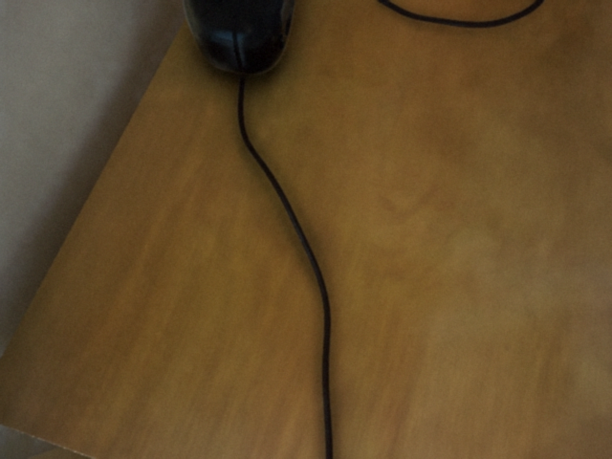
**Question:** For the log: distance between the surface at 55,51 and the black cable at 455,22?
**Answer:** The 3D distance between the surface at 55,51 and the black cable at 455,22 comes to 24.5 cm.

**Question:** Camera-to-black cable at 455,22 range?
**Answer:** The black cable at 455,22 appears at a camera distance of 29.7 cm.

**Question:** Which one is farther, camera-wise: the surface at 404,14 or the surface at 33,195?
**Answer:** Between the surface at 404,14 and the surface at 33,195, the object deeper in the scene is the surface at 404,14.

**Question:** How far does the surface at 274,54 lie from the point of view of this shot?
**Answer:** From where the picture was taken, the surface at 274,54 is about 27.6 cm away.

**Question:** Distance of the surface at 55,51 from the lens?
**Answer:** The surface at 55,51 sits 22.8 cm from the camera.

